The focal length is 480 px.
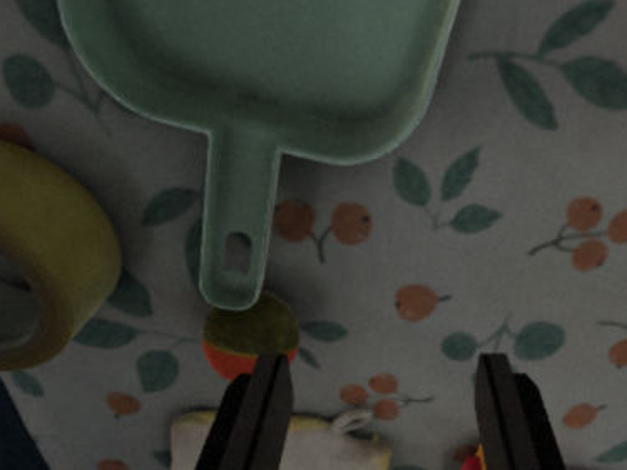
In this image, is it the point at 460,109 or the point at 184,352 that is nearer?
the point at 460,109

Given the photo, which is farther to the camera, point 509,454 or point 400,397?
point 400,397

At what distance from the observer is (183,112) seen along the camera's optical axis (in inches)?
7.83

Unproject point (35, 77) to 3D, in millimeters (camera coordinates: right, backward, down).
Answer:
(-114, -229, -65)

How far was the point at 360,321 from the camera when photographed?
0.895 feet

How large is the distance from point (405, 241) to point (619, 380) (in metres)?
0.172

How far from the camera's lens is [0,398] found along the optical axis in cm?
34.8

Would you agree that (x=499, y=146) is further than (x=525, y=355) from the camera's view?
No

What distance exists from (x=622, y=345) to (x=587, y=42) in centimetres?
17.8

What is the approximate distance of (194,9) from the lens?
0.201 meters

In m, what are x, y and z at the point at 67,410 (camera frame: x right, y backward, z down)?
(-0.161, -0.346, 0.119)

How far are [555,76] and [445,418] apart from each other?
0.225 metres

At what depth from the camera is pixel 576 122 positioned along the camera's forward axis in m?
0.198

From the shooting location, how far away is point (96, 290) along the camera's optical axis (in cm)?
25.0

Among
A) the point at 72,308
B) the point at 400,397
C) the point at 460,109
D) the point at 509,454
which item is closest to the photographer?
the point at 509,454

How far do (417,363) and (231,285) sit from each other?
127mm

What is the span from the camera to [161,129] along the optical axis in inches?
9.12

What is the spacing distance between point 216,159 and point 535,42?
138 mm

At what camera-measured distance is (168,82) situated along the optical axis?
0.699ft

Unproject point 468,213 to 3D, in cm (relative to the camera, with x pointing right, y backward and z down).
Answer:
(7.8, -22.9, -1.1)

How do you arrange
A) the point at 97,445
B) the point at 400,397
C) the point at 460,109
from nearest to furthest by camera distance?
the point at 460,109
the point at 400,397
the point at 97,445

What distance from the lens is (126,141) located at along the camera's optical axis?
23.7 cm

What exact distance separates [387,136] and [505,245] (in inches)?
3.63
